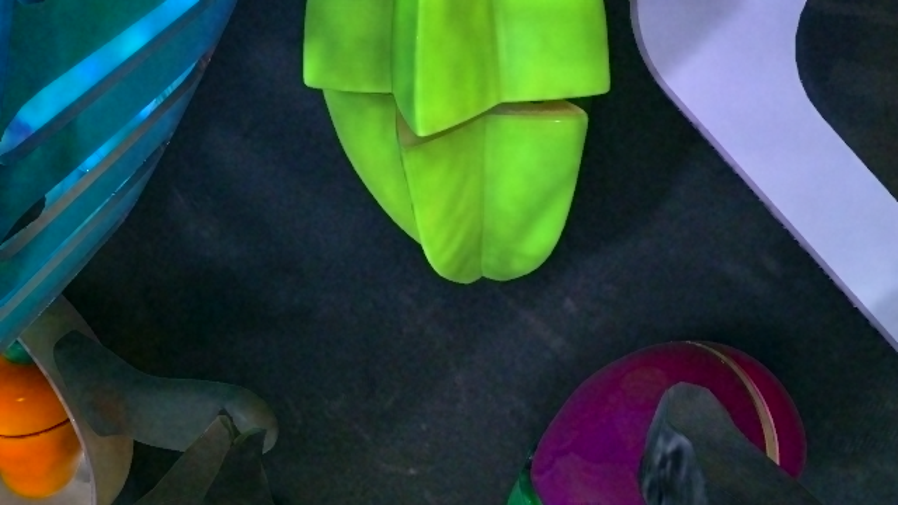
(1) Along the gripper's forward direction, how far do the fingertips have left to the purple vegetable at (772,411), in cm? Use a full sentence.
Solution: Along where the gripper points, the separation between its tips and the purple vegetable at (772,411) is 3.3 centimeters.
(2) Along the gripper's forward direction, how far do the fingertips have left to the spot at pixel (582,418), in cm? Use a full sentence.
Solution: Along where the gripper points, the separation between its tips and the spot at pixel (582,418) is 4.3 centimeters.
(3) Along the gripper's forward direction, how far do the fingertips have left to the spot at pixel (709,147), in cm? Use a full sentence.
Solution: Along where the gripper points, the separation between its tips and the spot at pixel (709,147) is 6.7 centimeters.
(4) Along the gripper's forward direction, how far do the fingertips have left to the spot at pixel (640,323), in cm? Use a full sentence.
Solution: Along where the gripper points, the separation between its tips and the spot at pixel (640,323) is 6.7 centimeters.
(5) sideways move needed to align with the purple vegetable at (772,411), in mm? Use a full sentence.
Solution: I need to move sideways to line up with the purple vegetable at (772,411), and the move is 55 millimeters to the right.
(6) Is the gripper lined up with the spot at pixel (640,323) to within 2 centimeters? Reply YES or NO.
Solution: NO
